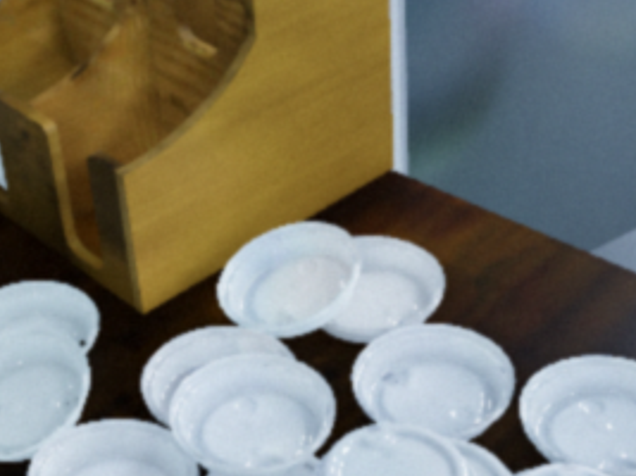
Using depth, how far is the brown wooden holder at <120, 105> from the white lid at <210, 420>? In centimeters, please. 26.7 centimetres
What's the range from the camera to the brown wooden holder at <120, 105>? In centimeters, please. 102.3 centimetres
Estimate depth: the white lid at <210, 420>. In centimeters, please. 85.2 centimetres
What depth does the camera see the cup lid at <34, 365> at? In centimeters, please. 89.1 centimetres
